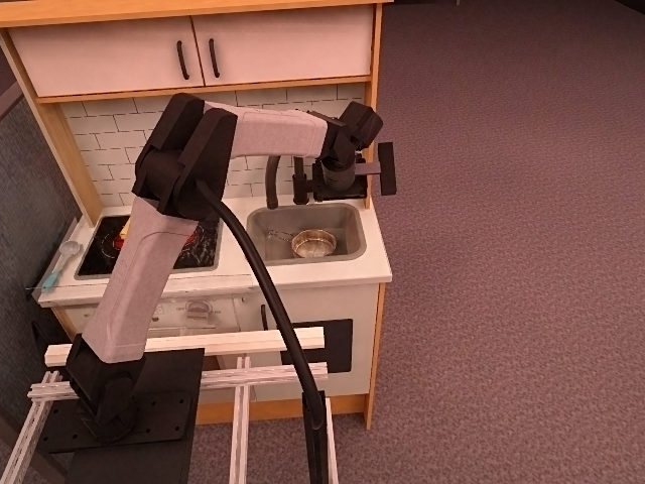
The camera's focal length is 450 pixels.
Is the tap spout at pixel column 268, row 174 nearer the camera than the silver metal pot at pixel column 314, row 240, or is it the reverse? Answer: The tap spout.
Range to the spoon at pixel column 68, row 252? Roughly is fine. Answer: 90 centimeters.
What's the distance to pixel column 495, row 448 from the camera position? Roughly is fine. Answer: 124 centimeters.
